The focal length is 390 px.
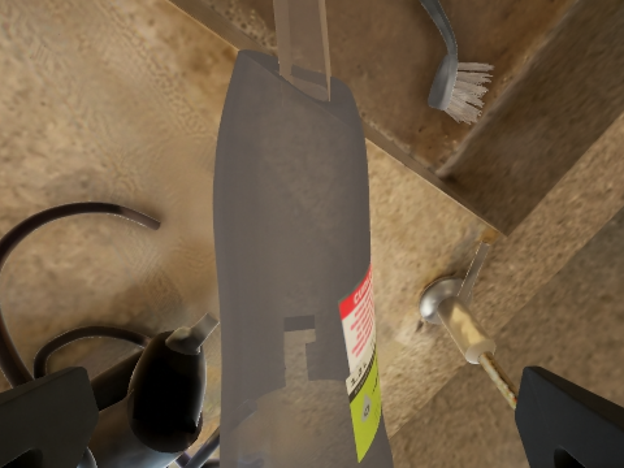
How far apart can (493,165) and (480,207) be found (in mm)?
45

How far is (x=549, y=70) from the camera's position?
0.34 m

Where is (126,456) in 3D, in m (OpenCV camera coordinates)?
(-0.093, 0.113, 0.205)

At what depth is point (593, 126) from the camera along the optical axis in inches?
10.94

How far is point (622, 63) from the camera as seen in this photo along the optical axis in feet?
0.92

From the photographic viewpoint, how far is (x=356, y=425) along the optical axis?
21.7 centimetres

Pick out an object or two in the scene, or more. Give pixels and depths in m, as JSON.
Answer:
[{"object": "sink", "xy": [580, 108], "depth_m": 0.296}, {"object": "grey tapered container", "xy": [289, 265], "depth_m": 0.179}, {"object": "grey dish brush", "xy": [462, 85], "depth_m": 0.342}]

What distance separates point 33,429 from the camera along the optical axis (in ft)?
0.23

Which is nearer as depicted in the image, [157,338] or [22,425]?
[22,425]

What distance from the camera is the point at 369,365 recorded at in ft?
0.74

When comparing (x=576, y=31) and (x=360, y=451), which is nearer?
(x=360, y=451)

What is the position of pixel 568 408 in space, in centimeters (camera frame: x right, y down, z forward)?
(4.2, 2.8, 6.0)

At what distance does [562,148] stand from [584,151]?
0.065ft

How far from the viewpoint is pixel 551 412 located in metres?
0.07

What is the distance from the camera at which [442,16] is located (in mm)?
329

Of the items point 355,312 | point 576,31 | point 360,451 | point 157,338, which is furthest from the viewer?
point 576,31

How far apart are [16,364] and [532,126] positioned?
0.38 m

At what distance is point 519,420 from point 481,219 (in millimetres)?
236
